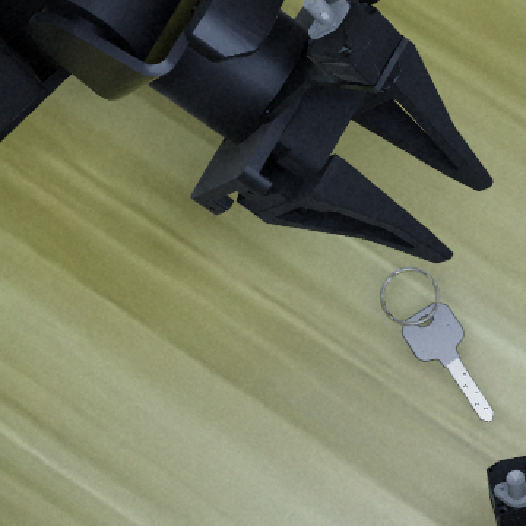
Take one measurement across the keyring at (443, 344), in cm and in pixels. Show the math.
Real size ~ 2.4 cm
Opposite edges: (422, 360), (464, 330)
Apparent size = sqrt((464 - 422)**2 + (360 - 330)**2) = 52 px
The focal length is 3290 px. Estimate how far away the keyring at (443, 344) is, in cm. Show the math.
Depth = focal length * real size / apparent size = 3290 * 2.4 / 52 = 151.8 cm
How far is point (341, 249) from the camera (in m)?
1.55
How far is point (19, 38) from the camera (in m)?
1.37
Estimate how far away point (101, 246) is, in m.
1.55
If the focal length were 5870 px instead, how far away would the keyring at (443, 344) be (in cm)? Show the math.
Depth = focal length * real size / apparent size = 5870 * 2.4 / 52 = 270.9 cm
